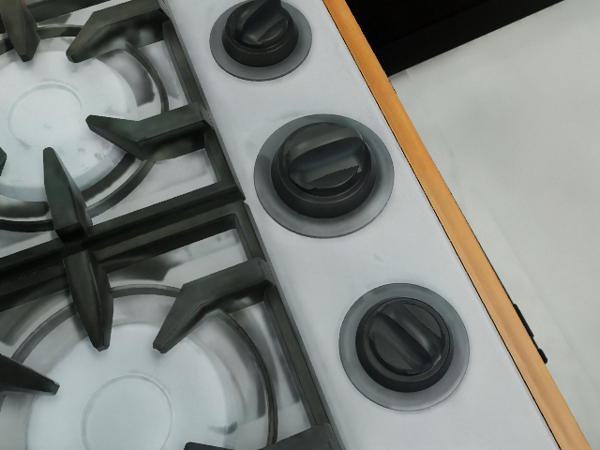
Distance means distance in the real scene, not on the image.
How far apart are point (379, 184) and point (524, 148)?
0.744 m

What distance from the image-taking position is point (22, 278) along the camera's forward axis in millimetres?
256

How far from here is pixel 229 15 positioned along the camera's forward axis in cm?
32.0

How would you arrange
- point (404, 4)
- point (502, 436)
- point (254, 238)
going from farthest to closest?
point (404, 4) > point (254, 238) > point (502, 436)

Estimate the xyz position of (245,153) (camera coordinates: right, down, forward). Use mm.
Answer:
(-24, -31, 289)

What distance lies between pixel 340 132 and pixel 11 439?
0.551 ft

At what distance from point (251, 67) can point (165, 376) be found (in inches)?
5.77

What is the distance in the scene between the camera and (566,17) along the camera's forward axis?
3.457 feet

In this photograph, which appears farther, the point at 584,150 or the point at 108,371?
the point at 584,150

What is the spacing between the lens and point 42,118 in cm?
29.3

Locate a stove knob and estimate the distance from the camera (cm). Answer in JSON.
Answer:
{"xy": [325, 172], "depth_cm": 26.5}

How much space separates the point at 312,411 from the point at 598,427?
0.687 m

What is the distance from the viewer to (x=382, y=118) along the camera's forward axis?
29.5cm

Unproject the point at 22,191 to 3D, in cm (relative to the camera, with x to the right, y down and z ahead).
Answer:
(-11.8, -1.4, 27.9)

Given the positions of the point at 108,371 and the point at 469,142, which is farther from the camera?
the point at 469,142

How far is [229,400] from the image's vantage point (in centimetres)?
24.0

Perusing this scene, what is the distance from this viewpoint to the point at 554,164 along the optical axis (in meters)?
0.944

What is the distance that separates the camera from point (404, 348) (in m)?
0.236
